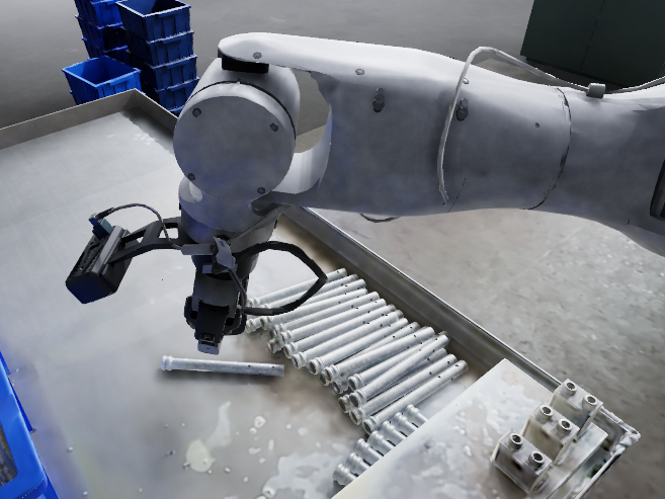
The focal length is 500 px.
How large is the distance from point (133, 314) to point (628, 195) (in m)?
0.49

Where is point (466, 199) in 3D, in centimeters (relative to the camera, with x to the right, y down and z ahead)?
(8.1, -3.3, 33.4)

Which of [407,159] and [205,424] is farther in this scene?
[205,424]

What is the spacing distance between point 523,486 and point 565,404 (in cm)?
7.3

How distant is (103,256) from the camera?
38.7cm

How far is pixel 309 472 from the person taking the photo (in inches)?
17.97

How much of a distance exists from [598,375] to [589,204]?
4.900 ft

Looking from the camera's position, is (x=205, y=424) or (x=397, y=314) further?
(x=397, y=314)

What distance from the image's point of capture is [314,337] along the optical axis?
53.4 centimetres

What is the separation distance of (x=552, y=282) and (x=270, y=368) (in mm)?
1630

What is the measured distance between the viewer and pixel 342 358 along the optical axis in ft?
1.73

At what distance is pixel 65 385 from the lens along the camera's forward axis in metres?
0.50

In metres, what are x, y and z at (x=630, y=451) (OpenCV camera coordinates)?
(0.742, 0.513, 1.474)

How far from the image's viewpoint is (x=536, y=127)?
0.31 meters

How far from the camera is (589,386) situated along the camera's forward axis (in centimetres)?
161.6

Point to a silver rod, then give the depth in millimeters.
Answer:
(206,366), 514 millimeters

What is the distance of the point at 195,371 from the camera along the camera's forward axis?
0.52 metres
